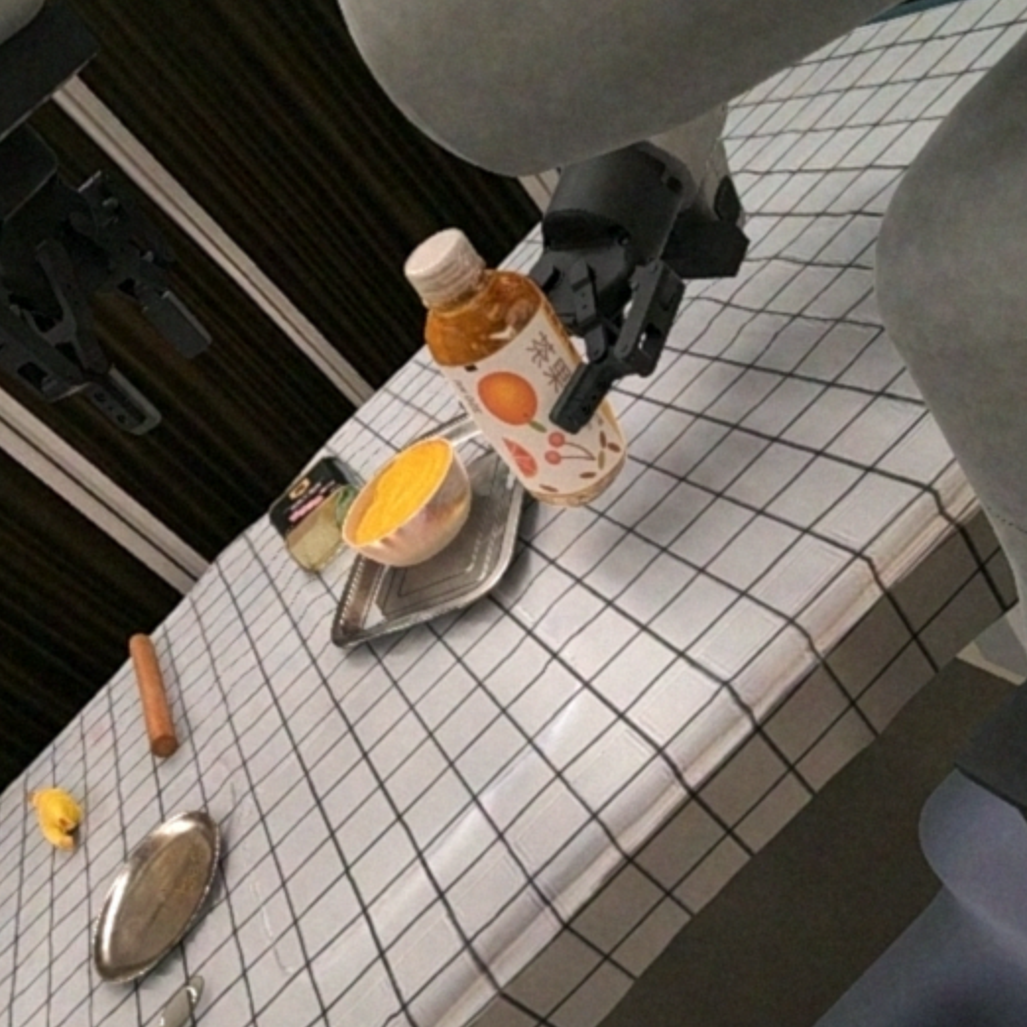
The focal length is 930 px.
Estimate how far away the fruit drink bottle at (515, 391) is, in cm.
54.3
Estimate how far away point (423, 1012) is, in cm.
47.9
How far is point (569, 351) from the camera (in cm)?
53.4
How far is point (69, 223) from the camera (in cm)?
47.7
